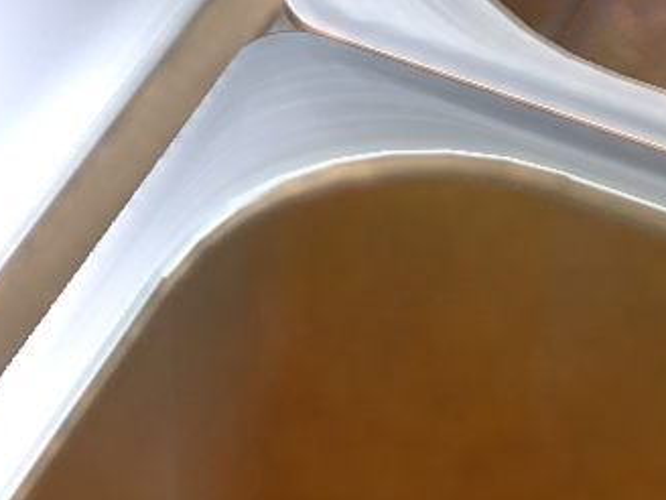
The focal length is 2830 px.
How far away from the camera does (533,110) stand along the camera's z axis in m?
0.481

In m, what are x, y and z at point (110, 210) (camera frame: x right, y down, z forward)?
(-0.036, -0.006, 0.459)

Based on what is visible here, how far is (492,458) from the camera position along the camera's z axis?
520 mm

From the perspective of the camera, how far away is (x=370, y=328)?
49.8 centimetres

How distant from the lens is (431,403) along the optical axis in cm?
51.3

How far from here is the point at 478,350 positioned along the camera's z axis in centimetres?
50.2

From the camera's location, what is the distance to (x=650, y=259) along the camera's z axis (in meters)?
0.471

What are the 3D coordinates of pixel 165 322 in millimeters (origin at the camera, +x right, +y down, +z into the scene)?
(-27, 12, 455)

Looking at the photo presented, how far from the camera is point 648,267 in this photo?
473 mm

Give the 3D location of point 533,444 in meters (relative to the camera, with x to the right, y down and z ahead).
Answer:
(0.036, 0.035, 0.514)

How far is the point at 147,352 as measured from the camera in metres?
0.452

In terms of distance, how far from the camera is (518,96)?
0.483 metres
